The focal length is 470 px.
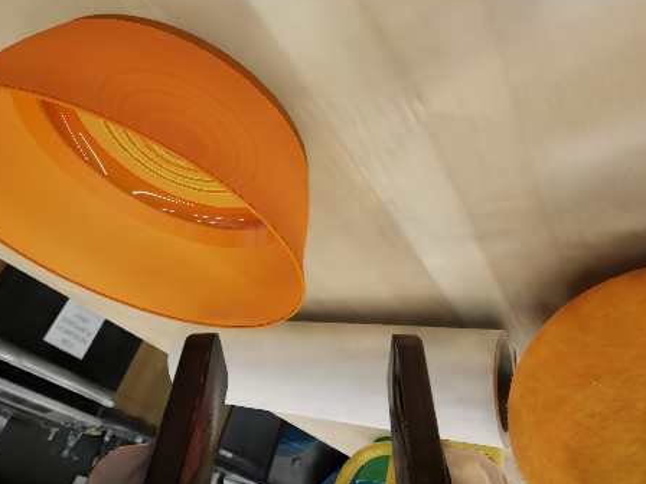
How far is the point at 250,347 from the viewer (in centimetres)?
27.3

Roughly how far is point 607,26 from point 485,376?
14.6cm

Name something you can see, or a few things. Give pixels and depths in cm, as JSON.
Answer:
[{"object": "orange bowl", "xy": [176, 213], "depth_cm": 20.7}]

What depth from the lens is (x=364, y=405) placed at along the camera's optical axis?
0.767 ft

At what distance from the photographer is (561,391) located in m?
0.141

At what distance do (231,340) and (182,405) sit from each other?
18.8 cm

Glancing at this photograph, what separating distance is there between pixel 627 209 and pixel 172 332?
335 millimetres

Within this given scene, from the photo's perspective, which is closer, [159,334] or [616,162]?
[616,162]

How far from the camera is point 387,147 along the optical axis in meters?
0.150

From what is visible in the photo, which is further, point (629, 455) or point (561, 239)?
point (561, 239)

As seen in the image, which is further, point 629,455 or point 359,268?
point 359,268

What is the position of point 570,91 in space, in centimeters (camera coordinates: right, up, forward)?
(6.2, 3.8, 11.7)

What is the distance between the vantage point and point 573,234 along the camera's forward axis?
16.1 cm

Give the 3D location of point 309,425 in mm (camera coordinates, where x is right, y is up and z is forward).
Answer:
(-16, -222, 573)

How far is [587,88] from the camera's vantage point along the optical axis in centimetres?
11.5

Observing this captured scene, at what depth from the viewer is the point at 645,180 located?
5.27 inches

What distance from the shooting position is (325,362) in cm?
24.5

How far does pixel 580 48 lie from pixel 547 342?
96 mm
